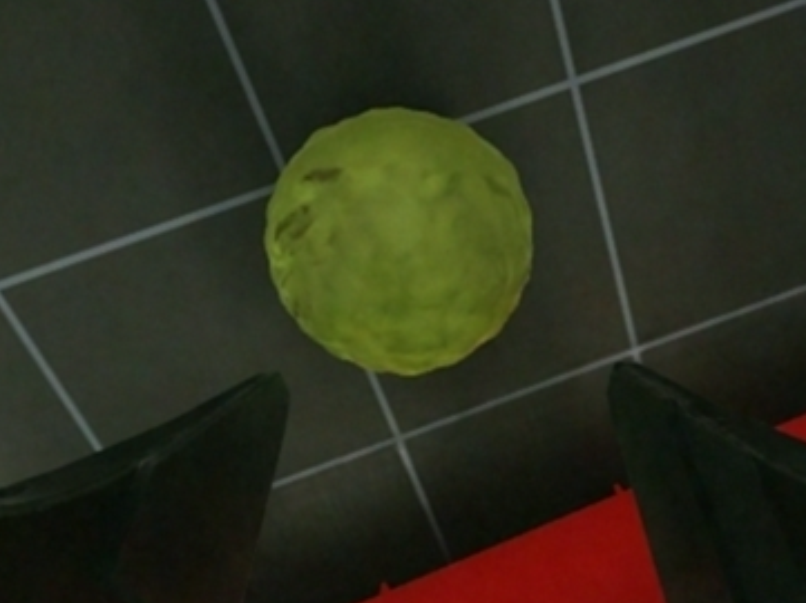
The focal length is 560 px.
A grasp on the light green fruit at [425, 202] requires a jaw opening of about 6.9 cm.
